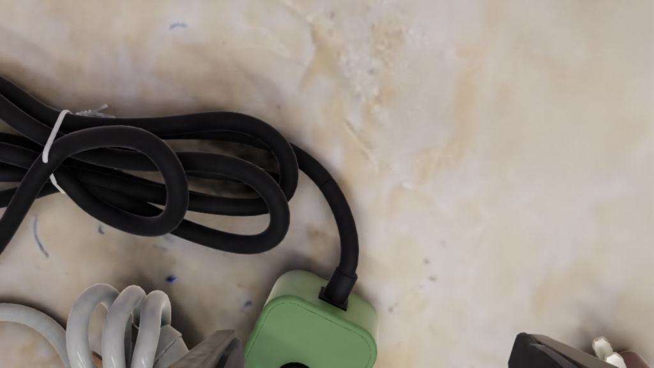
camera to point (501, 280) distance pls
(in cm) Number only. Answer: 24.3
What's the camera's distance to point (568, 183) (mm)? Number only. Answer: 233
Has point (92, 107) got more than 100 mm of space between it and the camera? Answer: yep
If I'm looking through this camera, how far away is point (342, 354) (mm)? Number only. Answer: 223
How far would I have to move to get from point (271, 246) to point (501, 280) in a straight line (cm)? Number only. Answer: 9.5
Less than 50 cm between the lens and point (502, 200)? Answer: yep
